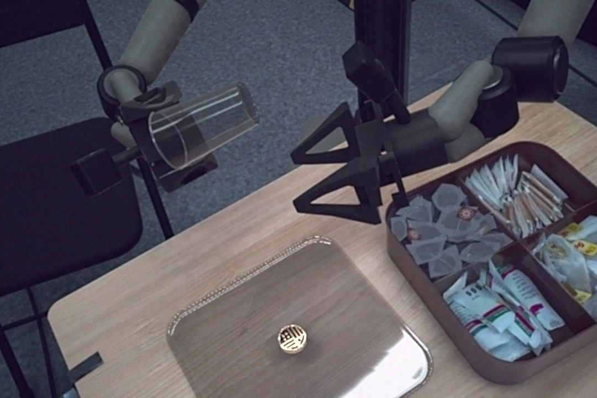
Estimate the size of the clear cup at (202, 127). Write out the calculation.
Physical size ≈ 10.9 cm
Edge pixels: (154, 145), (256, 108)
Apparent size = √((256 − 154)² + (145 − 108)²) = 109 px
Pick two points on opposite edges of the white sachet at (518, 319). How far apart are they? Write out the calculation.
Physical size ≈ 10.7 cm
Edge pixels: (480, 271), (541, 348)
Apparent size = √((541 − 480)² + (348 − 271)²) = 98 px
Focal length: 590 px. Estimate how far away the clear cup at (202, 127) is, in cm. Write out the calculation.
Distance = focal length × physical size ÷ apparent size = 590 × 10.9 ÷ 109 = 59.0 cm
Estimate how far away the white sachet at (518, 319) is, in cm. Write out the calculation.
Distance = focal length × physical size ÷ apparent size = 590 × 10.7 ÷ 98 = 64.4 cm
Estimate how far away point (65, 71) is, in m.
2.174
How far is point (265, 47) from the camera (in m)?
2.138
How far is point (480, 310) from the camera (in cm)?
66.0
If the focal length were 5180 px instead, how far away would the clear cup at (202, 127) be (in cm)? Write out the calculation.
Distance = focal length × physical size ÷ apparent size = 5180 × 10.9 ÷ 109 = 518.0 cm
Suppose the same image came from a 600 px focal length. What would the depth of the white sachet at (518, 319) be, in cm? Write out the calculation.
Distance = focal length × physical size ÷ apparent size = 600 × 10.7 ÷ 98 = 65.5 cm
